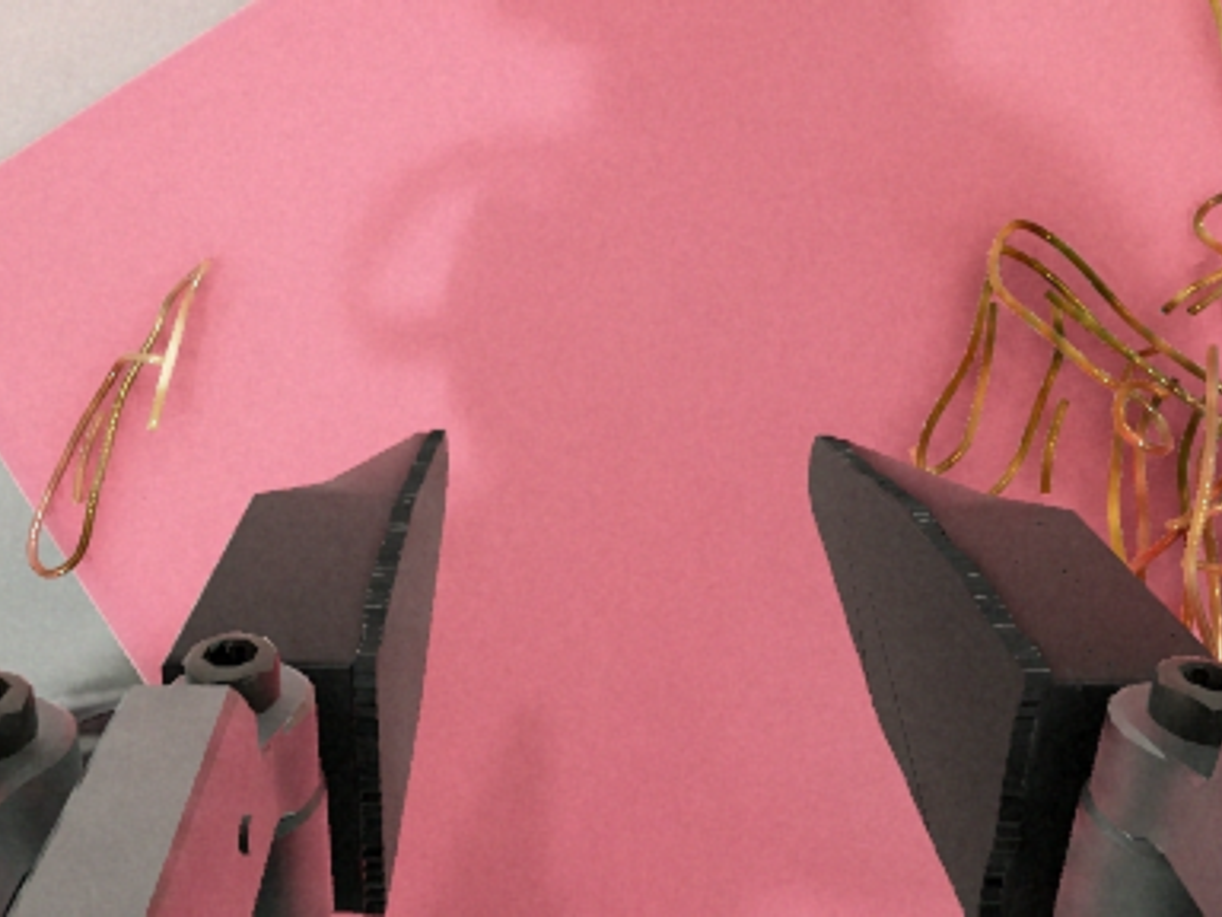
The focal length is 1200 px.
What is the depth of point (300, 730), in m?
0.068
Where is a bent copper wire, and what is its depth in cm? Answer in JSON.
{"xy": [1163, 383], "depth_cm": 21.3}
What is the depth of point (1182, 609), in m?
0.206
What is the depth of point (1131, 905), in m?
0.068
